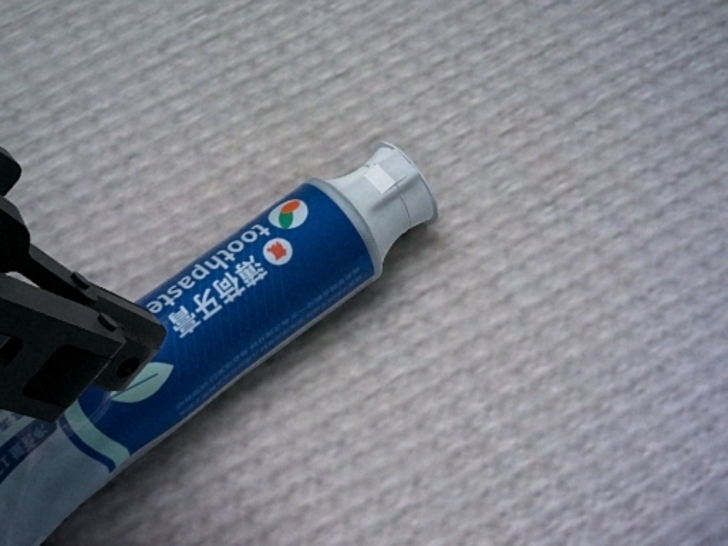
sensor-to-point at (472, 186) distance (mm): 576
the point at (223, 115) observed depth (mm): 604
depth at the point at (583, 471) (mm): 509
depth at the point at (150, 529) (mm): 511
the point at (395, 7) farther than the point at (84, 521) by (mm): 113
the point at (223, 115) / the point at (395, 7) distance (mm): 75
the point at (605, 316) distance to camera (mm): 541
